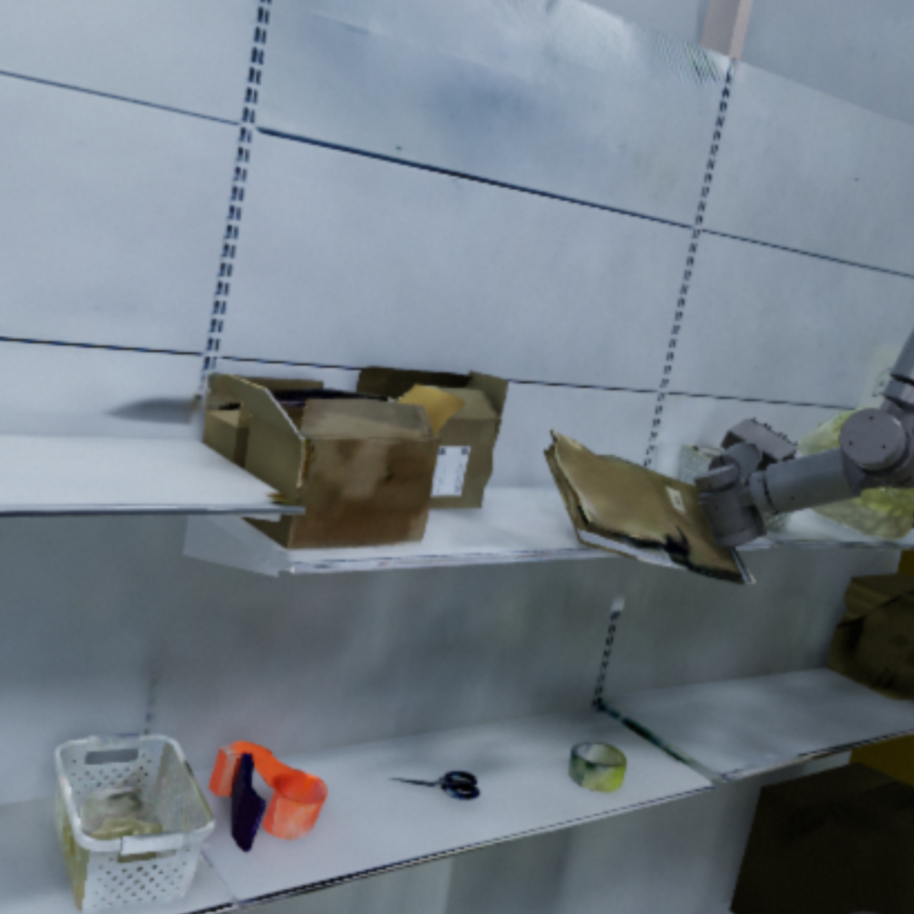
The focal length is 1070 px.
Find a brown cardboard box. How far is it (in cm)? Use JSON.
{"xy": [355, 471], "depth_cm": 128.8}
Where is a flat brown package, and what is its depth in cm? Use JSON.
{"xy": [654, 500], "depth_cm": 164.0}
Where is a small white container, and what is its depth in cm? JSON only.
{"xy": [79, 870], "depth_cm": 121.8}
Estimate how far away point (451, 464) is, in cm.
154.7
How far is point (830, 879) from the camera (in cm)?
223.5
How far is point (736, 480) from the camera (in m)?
1.609
